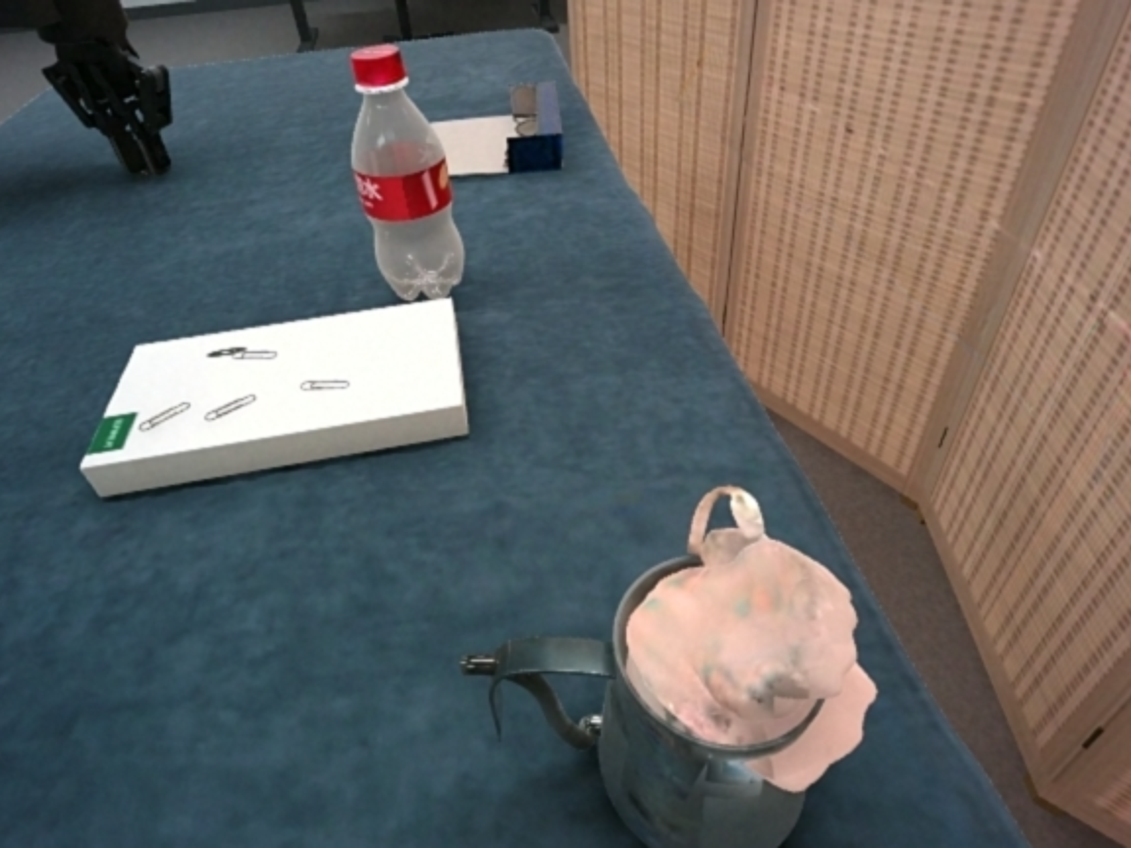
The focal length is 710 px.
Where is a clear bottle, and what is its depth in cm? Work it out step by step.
Pixel: (387, 122)
Endpoints: (384, 86), (424, 294)
Size in the image = √((424 − 384)² + (294 − 86)²) = 212 px
Real size ≈ 12.8 cm
Depth = focal length × real size / size in the image = 710 × 12.8 / 212 = 42.9 cm
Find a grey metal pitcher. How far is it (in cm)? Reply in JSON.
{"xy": [670, 782], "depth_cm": 20.3}
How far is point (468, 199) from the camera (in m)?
0.63
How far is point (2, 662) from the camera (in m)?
0.30
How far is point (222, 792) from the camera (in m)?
0.26
